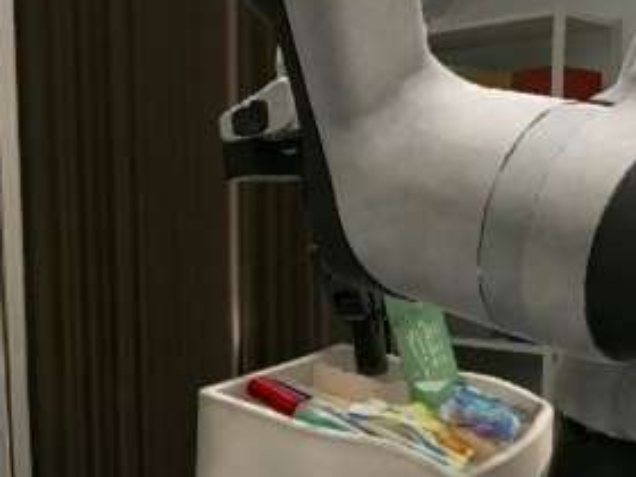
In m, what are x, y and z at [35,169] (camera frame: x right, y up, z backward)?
(-0.327, 0.079, -1.140)

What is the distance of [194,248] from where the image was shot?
119.1cm

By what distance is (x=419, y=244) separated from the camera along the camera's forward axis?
39.9cm

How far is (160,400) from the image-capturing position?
1.185m

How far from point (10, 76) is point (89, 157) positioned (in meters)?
0.125

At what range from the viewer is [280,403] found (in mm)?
553

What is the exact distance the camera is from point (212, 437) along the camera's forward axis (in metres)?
0.527

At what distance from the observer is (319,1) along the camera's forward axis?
1.212ft

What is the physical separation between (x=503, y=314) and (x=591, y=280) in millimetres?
47

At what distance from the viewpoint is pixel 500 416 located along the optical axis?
570 millimetres

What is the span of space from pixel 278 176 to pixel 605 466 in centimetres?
34.9

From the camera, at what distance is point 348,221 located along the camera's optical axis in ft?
1.393

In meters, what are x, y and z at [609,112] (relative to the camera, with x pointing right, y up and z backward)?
(0.107, 0.045, -0.378)
